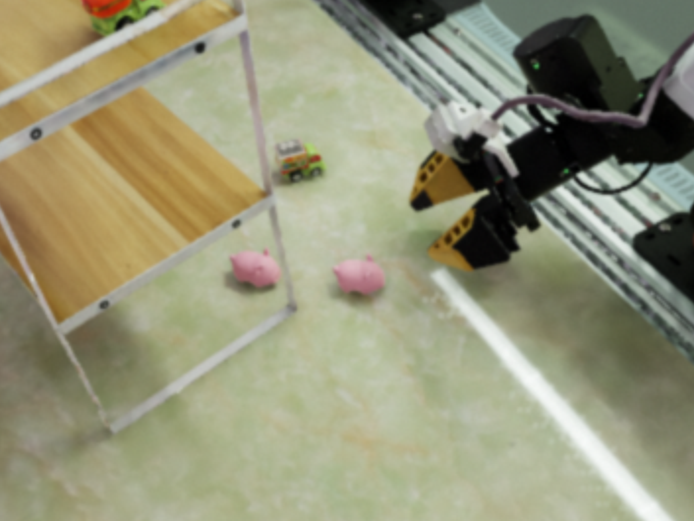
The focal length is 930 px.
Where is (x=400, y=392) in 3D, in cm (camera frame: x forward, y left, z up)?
(81.9, -4.7, -11.6)

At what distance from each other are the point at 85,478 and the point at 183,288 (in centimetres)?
21.7

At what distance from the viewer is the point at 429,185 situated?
0.887m

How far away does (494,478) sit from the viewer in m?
0.758

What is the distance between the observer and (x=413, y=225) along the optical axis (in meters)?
0.953

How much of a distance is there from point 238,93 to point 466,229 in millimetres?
416

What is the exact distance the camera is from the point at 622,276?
916mm

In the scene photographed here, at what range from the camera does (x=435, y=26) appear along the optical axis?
1.178 meters

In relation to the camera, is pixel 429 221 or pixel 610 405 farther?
pixel 429 221

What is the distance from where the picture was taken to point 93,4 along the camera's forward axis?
1.960ft

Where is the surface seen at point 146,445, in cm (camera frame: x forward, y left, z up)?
(79.7, 17.3, -16.0)

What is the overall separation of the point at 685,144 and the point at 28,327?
0.614 m

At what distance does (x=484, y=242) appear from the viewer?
81.8 cm

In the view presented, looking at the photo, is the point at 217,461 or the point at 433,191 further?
the point at 433,191

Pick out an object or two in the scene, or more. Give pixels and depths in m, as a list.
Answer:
- toy truck (288, 160): 0.981 m
- wooden shelf (71, 150): 0.816 m
- pink plastic toy pig (372, 276): 0.882 m

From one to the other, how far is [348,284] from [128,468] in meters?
0.263

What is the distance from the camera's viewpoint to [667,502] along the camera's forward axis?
73.6 cm

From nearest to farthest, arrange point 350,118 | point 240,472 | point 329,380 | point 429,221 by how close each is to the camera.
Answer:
point 240,472, point 329,380, point 429,221, point 350,118
